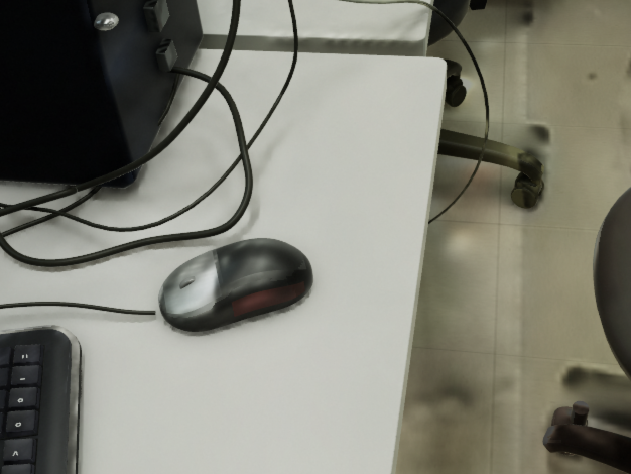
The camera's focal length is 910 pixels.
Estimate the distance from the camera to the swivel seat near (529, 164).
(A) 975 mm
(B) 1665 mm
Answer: B
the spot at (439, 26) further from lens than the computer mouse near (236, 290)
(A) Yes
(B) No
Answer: A
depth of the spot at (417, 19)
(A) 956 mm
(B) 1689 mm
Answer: A
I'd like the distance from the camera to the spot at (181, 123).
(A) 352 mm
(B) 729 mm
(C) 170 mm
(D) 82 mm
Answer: B
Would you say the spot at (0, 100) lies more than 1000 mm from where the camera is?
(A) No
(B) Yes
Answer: A
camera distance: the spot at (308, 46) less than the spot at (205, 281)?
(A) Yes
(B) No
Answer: B
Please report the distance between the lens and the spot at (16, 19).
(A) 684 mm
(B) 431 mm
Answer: A
